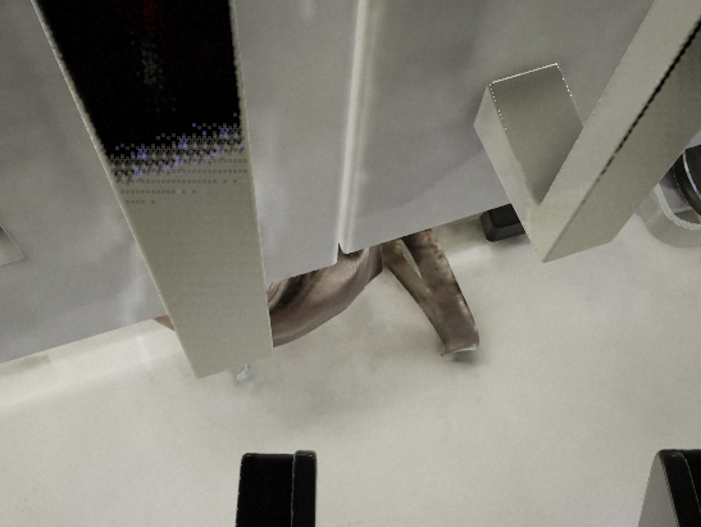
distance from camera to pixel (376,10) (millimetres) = 154
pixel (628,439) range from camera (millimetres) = 770
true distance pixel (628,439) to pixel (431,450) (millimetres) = 132
